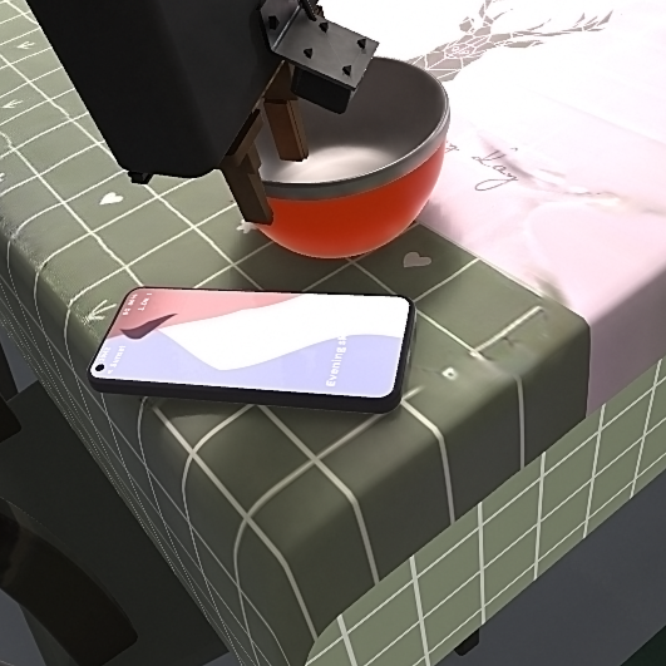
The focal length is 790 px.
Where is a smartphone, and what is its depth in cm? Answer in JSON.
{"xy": [226, 351], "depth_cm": 38.6}
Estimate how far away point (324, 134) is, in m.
0.466
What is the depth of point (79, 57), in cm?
25.4
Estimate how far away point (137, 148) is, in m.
0.284
